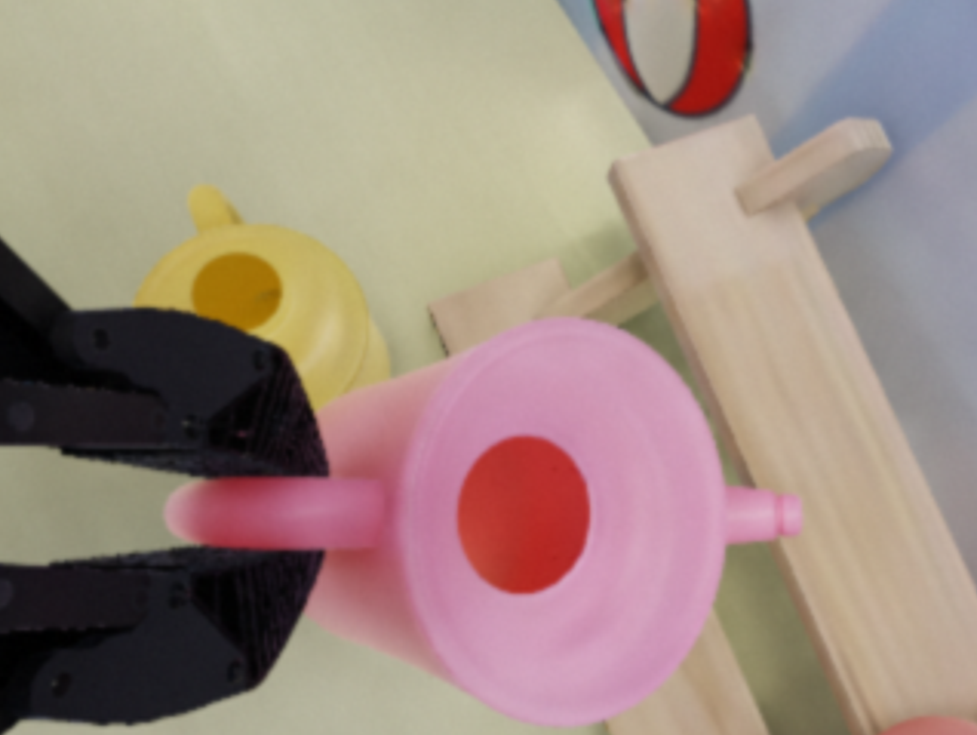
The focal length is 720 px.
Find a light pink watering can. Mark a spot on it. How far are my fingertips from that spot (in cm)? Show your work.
Where the fingertips would meet: pixel (309, 514), depth ≈ 19.4 cm
Light pink watering can: pixel (508, 561), depth ≈ 28.7 cm
Ahead = object depth - fingertip depth = 28.7 - 19.4 = 9.3 cm
Right of the fingertips ≈ 4.3 cm
Down from the fingertips ≈ 3.2 cm
Total distance = sqrt(ahead^2 + right^2 + down^2) = sqrt(9.3^2 + 4.3^2 + 3.2^2) = 10.7 cm
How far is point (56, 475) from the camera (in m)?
0.389
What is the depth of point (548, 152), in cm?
46.9
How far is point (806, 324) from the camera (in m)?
0.331
